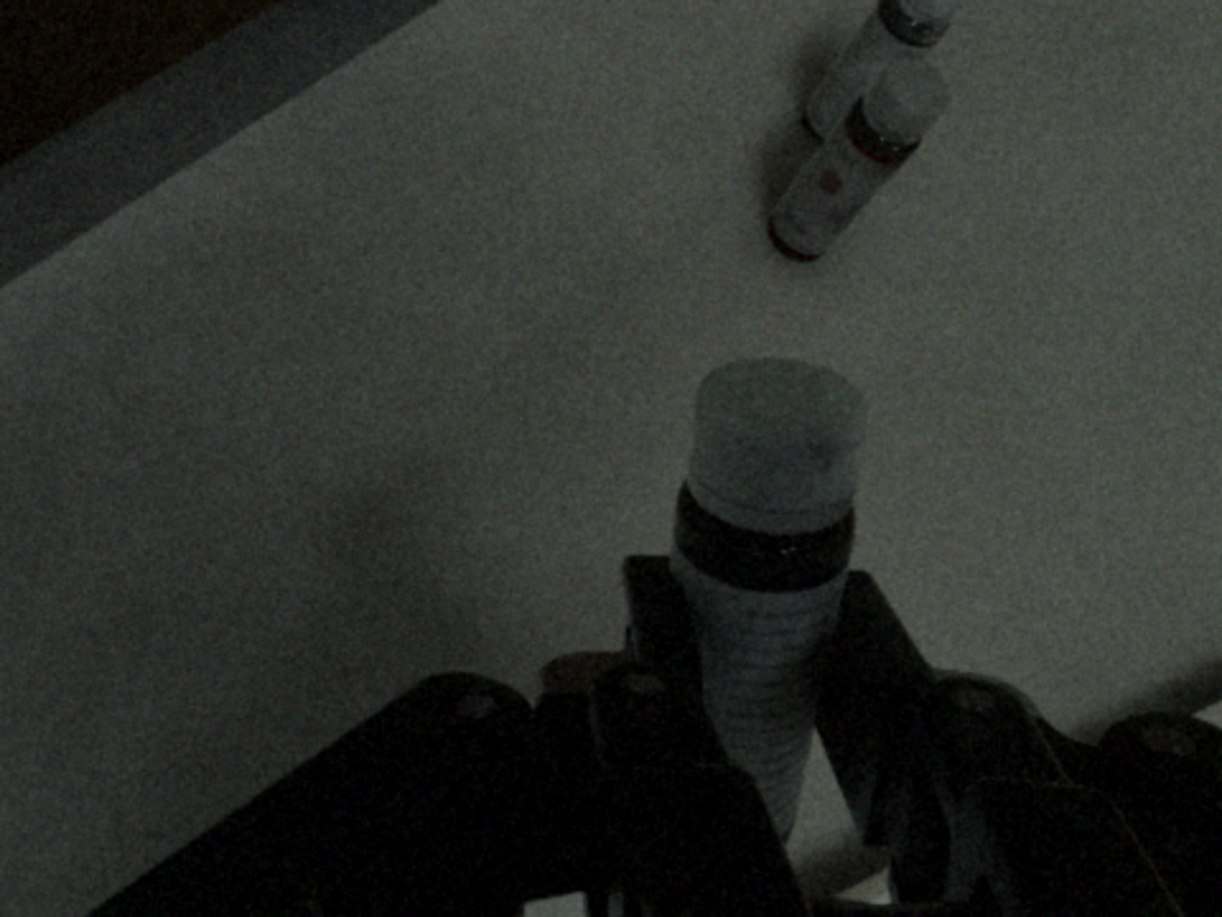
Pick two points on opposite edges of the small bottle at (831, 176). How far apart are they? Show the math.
Actual size ≈ 2.3 cm
Edge pixels: (810, 160), (867, 204)
Size in the image = √((867 - 810)² + (204 - 160)²) = 72 px
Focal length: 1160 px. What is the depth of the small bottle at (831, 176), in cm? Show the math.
Distance = focal length · actual size / size in the image = 1160 · 2.3 / 72 = 37.1 cm
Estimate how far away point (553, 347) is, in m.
0.364
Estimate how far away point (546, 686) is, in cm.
13.5
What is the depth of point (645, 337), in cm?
37.5
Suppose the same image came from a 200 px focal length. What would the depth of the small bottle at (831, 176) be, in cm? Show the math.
Distance = focal length · actual size / size in the image = 200 · 2.3 / 72 = 6.4 cm
